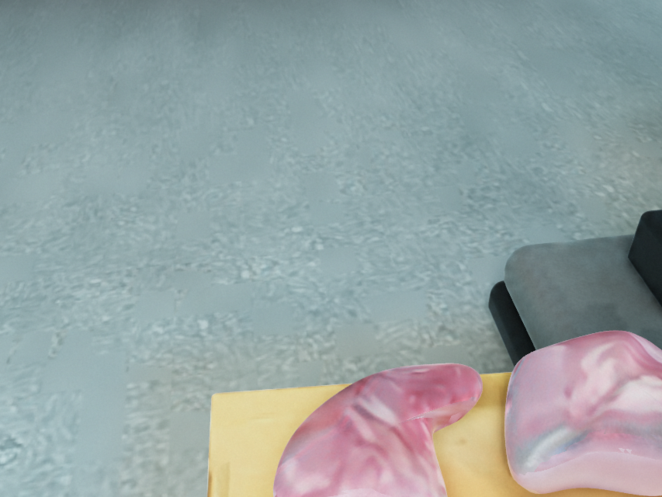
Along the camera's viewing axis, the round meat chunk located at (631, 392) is 17.0 inches out.
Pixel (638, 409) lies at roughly 16.5 inches from the camera.
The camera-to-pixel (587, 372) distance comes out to 17.7 inches.
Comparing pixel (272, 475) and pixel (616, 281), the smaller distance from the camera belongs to pixel (272, 475).
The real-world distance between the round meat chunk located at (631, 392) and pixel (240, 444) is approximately 9.8 inches.
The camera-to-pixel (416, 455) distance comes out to 16.7 inches.
